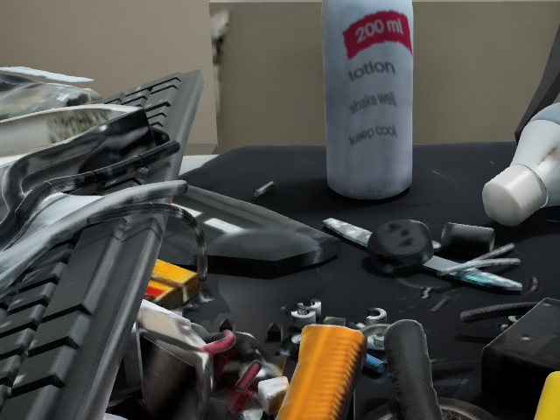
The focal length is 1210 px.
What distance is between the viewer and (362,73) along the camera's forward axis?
2.036 feet

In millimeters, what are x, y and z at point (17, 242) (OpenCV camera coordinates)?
(-101, 13, 462)

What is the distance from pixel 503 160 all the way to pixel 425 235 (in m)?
0.15

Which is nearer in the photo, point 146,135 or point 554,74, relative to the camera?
point 146,135

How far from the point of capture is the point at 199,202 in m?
0.64

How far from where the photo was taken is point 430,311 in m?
0.54

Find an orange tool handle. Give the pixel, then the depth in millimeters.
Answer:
(345, 349), 449 millimeters

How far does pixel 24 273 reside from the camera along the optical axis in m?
0.45

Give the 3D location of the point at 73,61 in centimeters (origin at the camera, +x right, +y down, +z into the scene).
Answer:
(-30.6, -21.9, 178.7)

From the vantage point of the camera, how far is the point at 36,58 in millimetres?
1793

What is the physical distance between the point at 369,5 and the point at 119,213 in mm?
216

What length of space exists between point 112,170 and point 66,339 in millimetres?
146

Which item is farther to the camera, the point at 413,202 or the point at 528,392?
the point at 413,202

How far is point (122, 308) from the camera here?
0.40 meters

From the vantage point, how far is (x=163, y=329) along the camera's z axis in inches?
17.80

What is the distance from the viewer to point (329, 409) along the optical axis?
1.354ft

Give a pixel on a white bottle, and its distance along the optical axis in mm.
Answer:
[384,130], 633 mm

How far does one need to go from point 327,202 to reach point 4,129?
175mm

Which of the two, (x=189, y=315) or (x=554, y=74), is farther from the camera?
(x=554, y=74)
